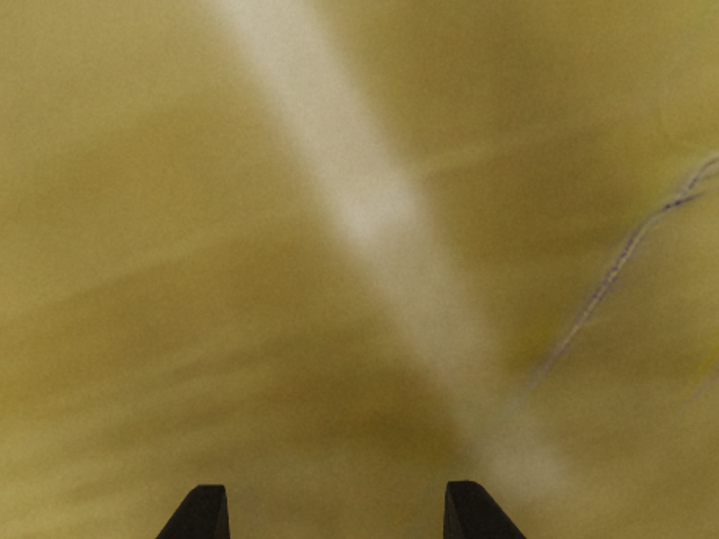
what is distance between pixel (633,284) and pixel (0,323)
A) 5.6 cm B) 10.2 cm C) 3.1 cm
B
What's the straight distance from pixel (522,408) over to pixel (643,296)?
A) 2.6 cm B) 1.2 cm
A
Give me the range from the camera to pixel (126,243).
A) 17.4 cm B) 25.9 cm C) 38.4 cm D) 11.7 cm
A
In this picture, how far from the camera is pixel (633,284)?
A) 17.3 cm B) 11.0 cm
A
Looking at this photo, what's the depth of pixel (522,408)?
A) 29.2 cm B) 17.7 cm
B
What's the camera depth reading for pixel (35,94)?
A) 37.2 cm B) 17.0 cm
B
Guess how far pixel (643,296) is from the lens.
A) 28.4 cm B) 46.5 cm C) 17.3 cm
C
What's the length of the vector from pixel (126,243) to pixel (35,94)?
A) 4.8 cm B) 2.8 cm
B
